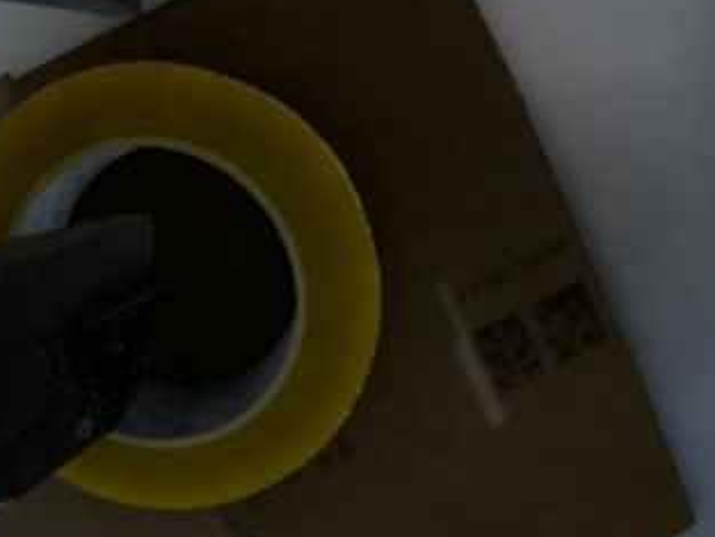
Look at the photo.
(1) Pick the nearer of the spot at column 87, row 92 and the spot at column 476, row 35.
Solution: spot at column 87, row 92
(2) Depth to the yellow tape roll at column 87, row 119, please. Report lengths in m. Digits only.
Solution: 0.195
(3) What is the distance between the camera and the spot at column 186, row 51? Report lengths in m. Digits only.
Solution: 0.236
